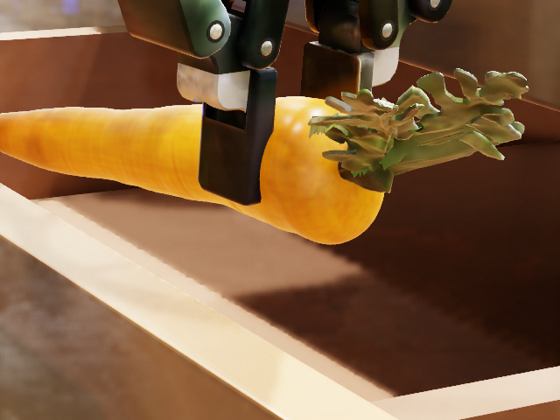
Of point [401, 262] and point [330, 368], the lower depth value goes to point [330, 368].
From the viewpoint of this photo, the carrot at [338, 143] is 48.9 centimeters away.
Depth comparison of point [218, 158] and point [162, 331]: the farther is point [218, 158].
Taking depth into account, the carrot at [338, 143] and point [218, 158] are 3.3 centimeters apart.
